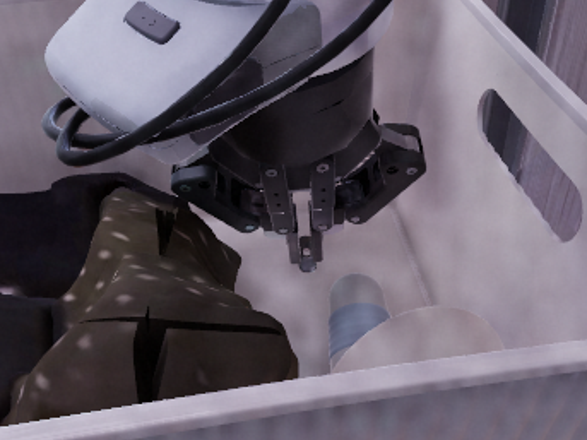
Q: How far into the scene is the surface at <52, 112>, counting from the camera?
A) 12.6 cm B) 25.7 cm
A: B
Q: Checking: how far is the surface at <577, 71> from the surface at <507, 295>?
A) 140.7 cm B) 84.9 cm C) 51.3 cm
A: C
Q: For this image, is the surface at <96, 206> less than 88 cm away from the camera?
A) No B) Yes
A: B
Q: Can you tell how far the surface at <507, 295> is from the camera?
A) 31.5 cm B) 44.5 cm C) 22.3 cm
A: A
